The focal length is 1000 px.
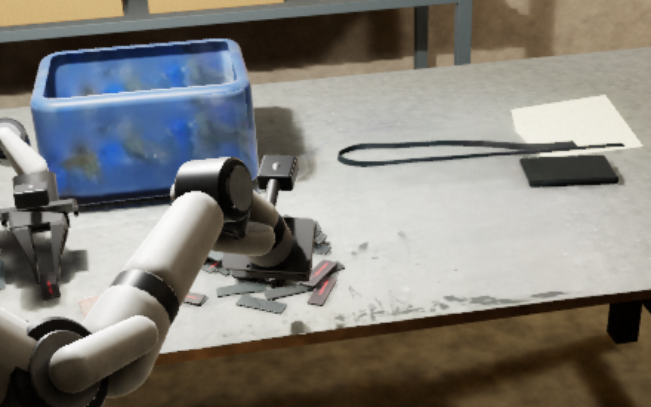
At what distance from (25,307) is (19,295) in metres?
0.033

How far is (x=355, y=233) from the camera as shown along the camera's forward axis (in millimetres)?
1441

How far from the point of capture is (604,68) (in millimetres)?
1994

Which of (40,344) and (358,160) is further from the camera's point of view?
(358,160)

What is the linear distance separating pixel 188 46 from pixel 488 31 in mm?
1524

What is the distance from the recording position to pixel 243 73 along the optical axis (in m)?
1.509

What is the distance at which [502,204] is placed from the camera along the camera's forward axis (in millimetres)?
1500

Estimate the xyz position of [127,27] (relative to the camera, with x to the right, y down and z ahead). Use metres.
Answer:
(-0.459, -0.409, 2.313)

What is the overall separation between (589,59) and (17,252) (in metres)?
1.216

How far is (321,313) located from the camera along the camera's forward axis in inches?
49.74

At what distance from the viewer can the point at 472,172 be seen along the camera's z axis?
160.2 cm

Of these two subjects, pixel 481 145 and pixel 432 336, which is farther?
pixel 432 336

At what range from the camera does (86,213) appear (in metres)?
1.523

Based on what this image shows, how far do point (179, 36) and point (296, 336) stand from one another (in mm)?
1735

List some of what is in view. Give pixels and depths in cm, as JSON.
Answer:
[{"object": "black rectangular slab", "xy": [533, 173], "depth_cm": 156.1}, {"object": "long black flat strap", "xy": [555, 148], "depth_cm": 165.5}]

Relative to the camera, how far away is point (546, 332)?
2.409 m

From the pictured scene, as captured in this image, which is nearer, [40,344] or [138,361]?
[40,344]

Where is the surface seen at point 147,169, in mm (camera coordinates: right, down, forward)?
(-268, -51, 1501)
